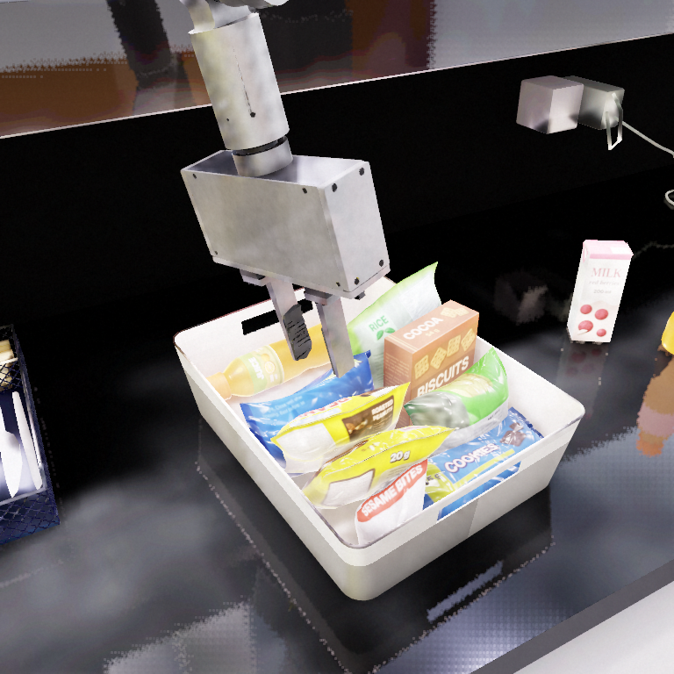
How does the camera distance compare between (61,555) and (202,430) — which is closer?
(61,555)

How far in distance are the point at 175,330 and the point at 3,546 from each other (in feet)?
1.148

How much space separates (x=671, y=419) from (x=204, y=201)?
0.523m

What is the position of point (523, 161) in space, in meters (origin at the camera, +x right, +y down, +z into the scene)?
(0.327, -0.307, 1.139)

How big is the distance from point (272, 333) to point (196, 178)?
0.269 metres

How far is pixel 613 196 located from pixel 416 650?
3.194 ft

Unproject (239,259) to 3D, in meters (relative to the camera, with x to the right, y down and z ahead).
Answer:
(-0.079, -0.063, 0.524)

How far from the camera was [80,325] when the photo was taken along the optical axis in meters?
0.865

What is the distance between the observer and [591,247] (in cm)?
75.0

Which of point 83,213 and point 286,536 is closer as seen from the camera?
point 286,536

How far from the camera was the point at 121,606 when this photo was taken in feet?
1.688

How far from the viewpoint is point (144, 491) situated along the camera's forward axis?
2.019 feet

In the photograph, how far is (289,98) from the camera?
88.9 centimetres

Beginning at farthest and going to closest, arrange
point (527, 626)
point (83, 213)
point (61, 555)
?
point (83, 213) → point (61, 555) → point (527, 626)

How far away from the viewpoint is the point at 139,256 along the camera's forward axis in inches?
35.50

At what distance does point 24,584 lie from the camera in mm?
534

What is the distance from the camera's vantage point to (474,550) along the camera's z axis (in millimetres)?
551
